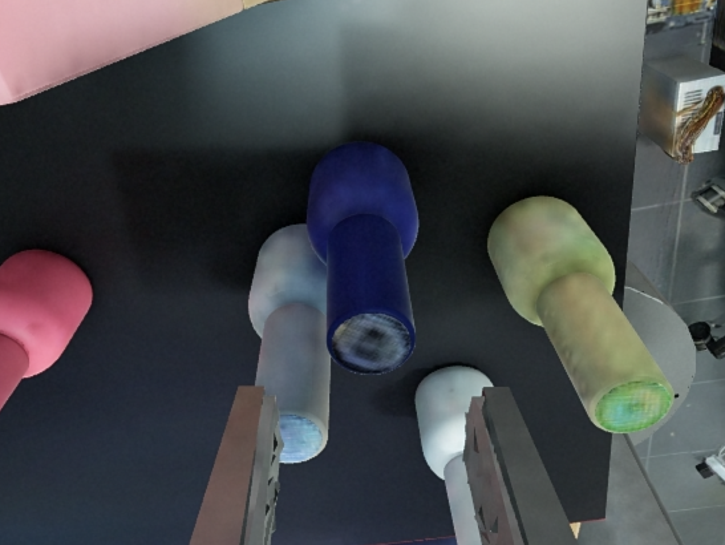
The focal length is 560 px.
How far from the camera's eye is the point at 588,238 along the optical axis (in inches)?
6.35

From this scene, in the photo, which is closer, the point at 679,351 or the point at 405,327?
the point at 405,327

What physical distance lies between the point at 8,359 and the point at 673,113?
1.178m

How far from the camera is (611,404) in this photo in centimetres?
12.9

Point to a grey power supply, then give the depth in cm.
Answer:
[671,116], 107.0 cm

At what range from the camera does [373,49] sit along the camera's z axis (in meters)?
0.155

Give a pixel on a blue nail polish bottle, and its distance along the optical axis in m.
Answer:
[385, 196], 0.145 m

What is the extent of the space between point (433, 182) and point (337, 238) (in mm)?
55

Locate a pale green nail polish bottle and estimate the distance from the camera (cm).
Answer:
[550, 239], 16.1 cm

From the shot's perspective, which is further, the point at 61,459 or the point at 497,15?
the point at 61,459

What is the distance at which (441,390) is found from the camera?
21.4 cm

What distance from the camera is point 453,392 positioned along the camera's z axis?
0.211 m

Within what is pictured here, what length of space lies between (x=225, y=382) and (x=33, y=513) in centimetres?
13.3

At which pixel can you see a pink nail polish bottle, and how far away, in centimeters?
[15, 299], 16.5 centimeters

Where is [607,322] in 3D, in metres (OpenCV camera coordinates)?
(0.059, 0.012, 0.139)

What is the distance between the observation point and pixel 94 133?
0.542 ft

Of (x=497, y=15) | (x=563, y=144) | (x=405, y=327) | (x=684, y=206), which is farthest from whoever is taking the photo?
(x=684, y=206)

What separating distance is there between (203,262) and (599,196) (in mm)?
135

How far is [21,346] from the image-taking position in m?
0.164

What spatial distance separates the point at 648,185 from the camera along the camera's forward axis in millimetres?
1307

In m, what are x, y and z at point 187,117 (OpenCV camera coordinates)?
(-0.053, -0.047, 0.164)
